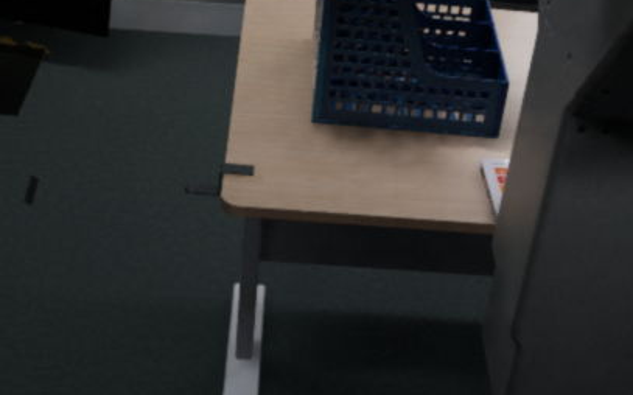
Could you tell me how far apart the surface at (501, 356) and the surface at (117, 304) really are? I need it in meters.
1.13
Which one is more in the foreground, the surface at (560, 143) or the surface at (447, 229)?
surface at (560, 143)
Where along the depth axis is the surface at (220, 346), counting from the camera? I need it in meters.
2.14
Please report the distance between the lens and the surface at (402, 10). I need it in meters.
1.48
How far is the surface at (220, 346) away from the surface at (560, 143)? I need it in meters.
1.23
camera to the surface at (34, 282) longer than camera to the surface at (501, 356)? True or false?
true
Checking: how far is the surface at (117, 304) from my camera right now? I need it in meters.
2.21
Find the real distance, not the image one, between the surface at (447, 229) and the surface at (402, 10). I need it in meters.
0.29
